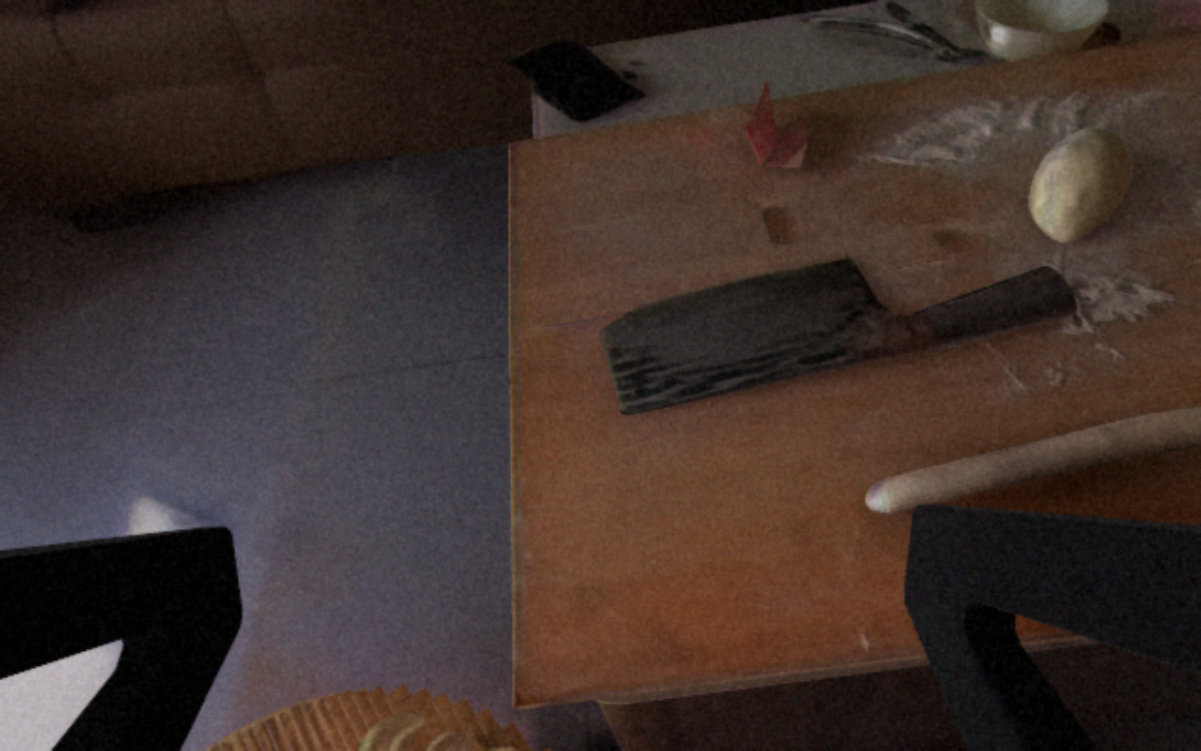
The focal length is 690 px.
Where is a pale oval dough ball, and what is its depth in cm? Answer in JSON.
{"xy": [1098, 168], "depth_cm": 47.5}
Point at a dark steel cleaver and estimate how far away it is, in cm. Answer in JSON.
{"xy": [708, 344], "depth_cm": 46.2}
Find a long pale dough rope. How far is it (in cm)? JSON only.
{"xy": [1183, 438], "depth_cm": 36.3}
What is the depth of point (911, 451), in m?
0.399
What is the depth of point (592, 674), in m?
0.344
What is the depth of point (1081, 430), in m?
0.380
